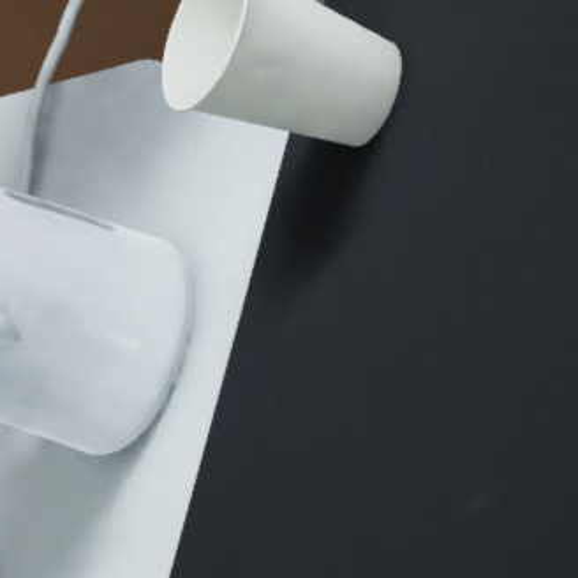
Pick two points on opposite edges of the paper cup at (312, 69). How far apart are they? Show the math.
Physical size ≈ 13.0 cm
Edges: (167, 40), (397, 86)
Size in the image = √((397 - 167)² + (86 - 40)²) = 235 px
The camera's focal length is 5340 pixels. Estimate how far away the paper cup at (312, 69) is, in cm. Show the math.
Depth = focal length × physical size / size in the image = 5340 × 13.0 / 235 = 295.4 cm
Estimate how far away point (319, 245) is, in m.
2.92
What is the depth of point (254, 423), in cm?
292.6
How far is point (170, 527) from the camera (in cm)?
300.8
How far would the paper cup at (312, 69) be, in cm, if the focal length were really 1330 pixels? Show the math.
Depth = focal length × physical size / size in the image = 1330 × 13.0 / 235 = 73.6 cm
